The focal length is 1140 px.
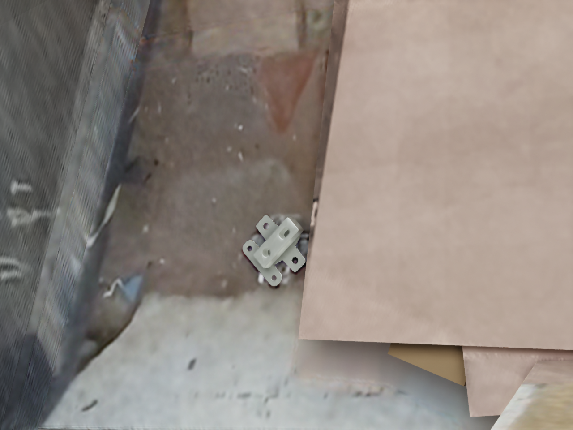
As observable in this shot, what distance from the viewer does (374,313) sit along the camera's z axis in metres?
0.93

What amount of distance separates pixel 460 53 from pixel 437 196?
115 mm

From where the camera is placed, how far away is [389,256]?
92.5 cm

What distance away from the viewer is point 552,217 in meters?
0.86

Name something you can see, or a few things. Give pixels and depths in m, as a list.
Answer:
- grey hinge [264,256]: 1.013 m

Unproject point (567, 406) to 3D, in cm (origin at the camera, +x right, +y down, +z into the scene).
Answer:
(19.3, 13.2, 78.7)

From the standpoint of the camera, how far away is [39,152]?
40.58 inches

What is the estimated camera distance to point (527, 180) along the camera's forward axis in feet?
2.87

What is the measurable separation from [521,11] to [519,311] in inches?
9.12

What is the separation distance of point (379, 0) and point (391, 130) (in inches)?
4.32

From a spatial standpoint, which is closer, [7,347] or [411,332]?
[411,332]

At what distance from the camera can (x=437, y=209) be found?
908 mm

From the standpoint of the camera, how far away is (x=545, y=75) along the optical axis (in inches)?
34.36

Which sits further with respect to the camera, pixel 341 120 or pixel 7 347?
pixel 7 347

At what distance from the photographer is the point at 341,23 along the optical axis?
96.4 centimetres

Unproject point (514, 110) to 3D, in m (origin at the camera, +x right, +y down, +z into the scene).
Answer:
(0.176, -0.080, 0.883)

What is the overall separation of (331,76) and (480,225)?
18.5 centimetres

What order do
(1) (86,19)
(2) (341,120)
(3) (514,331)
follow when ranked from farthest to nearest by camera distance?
(1) (86,19), (2) (341,120), (3) (514,331)
